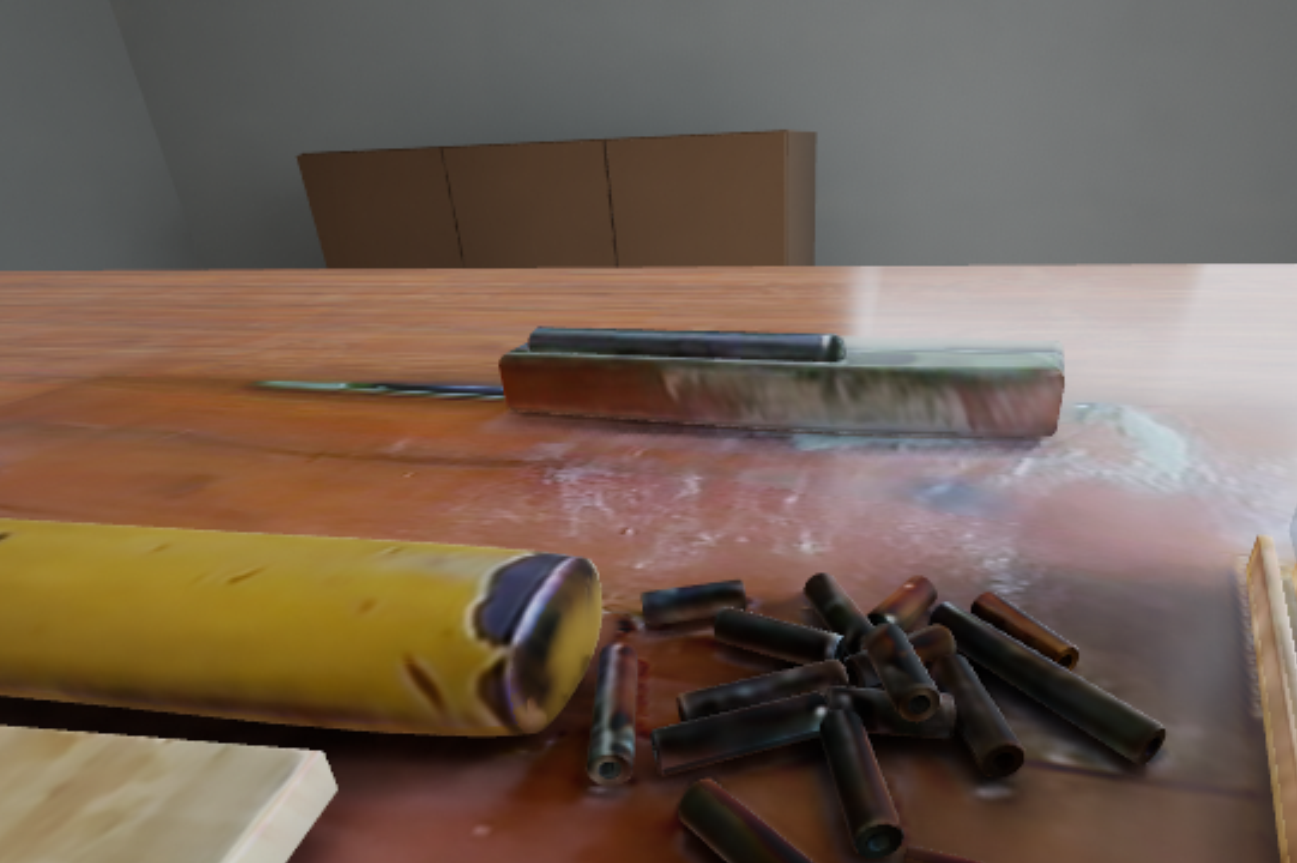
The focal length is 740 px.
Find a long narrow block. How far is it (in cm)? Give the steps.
Position in the image: (785, 394)
Edge pixels: (501, 372), (1064, 391)
Apparent span = √((1064 − 501)² + (391 − 372)²) = 563 px
True span ≈ 13.5 cm
Depth = focal length × true span ÷ apparent span = 740 × 13.5 ÷ 563 = 17.7 cm
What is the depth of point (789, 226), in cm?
164.5
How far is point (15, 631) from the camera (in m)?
0.08
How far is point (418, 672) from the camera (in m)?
0.08
